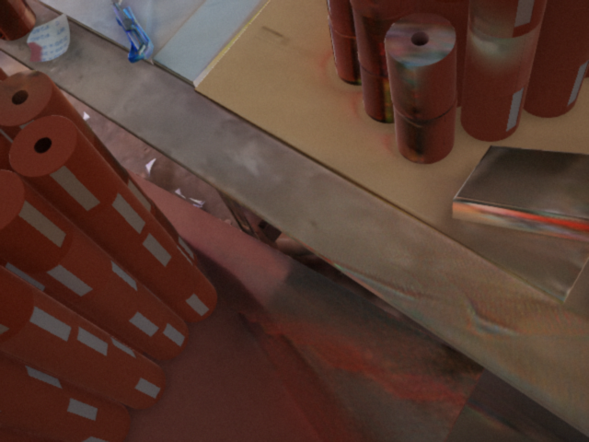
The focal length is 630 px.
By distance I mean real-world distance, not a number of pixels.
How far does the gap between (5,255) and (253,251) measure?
0.515 meters

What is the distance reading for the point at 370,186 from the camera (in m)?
0.850

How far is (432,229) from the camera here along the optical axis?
2.697ft

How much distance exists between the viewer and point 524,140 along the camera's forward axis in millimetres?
838

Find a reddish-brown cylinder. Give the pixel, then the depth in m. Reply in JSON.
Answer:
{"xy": [416, 50], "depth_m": 0.685}

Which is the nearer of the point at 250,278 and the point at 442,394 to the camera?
the point at 442,394

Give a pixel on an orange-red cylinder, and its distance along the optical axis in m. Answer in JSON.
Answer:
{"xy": [34, 412], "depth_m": 0.786}

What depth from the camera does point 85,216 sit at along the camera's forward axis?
2.387ft

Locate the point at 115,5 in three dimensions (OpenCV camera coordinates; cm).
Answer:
(-31.4, -37.8, 109.8)

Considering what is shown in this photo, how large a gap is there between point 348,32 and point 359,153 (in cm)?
16.3

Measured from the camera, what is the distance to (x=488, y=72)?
72.4cm

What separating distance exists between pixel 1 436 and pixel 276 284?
48.3 centimetres

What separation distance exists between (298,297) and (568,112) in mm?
509

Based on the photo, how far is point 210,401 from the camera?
40.11 inches

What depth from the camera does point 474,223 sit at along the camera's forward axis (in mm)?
798

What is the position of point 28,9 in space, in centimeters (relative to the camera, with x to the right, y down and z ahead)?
(-48.2, -38.3, 113.6)

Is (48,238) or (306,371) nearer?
(48,238)

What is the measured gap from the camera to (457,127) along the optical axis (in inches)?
34.08

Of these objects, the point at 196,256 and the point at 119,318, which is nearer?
the point at 119,318
